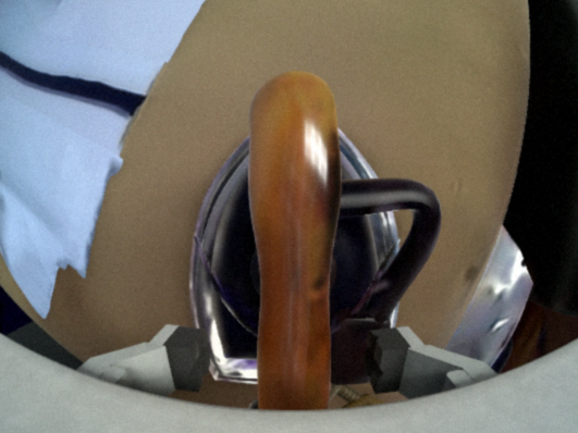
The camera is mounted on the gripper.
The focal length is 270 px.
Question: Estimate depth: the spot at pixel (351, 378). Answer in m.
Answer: About 0.124 metres.

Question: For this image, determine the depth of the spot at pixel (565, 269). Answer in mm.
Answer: About 239 millimetres.

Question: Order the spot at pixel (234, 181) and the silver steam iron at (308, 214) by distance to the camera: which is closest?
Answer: The silver steam iron at (308, 214).

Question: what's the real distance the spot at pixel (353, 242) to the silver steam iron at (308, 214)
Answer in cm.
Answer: About 6.2 centimetres.

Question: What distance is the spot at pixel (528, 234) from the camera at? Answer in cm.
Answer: About 23.7 centimetres.

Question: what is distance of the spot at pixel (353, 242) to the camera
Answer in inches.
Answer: About 5.3 inches.

